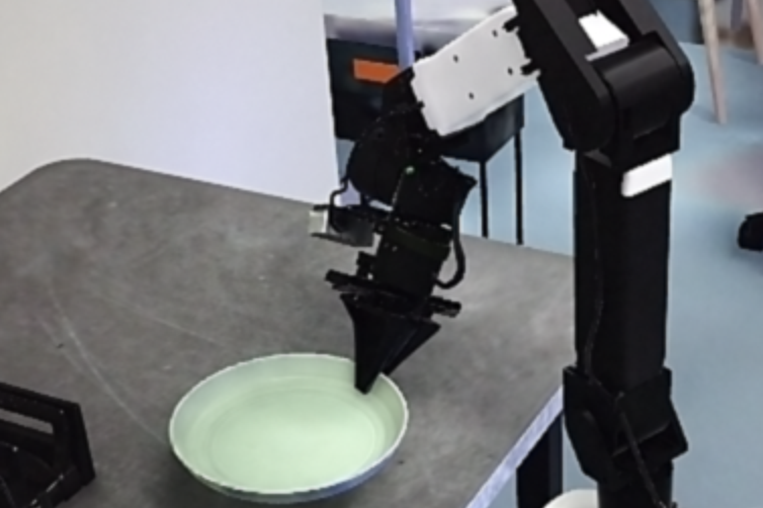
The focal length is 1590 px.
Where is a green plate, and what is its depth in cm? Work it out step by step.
Position in the image: (320, 444)
Endpoints: (170, 429), (406, 429)
Size in pixels = 406 - 170 = 236 px
True size ≈ 19.6 cm
Distance = focal length · true size / size in pixels = 1590 · 19.6 / 236 = 132.1 cm
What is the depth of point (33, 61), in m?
1.866
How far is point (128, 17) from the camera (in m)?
2.006
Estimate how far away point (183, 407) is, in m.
1.334
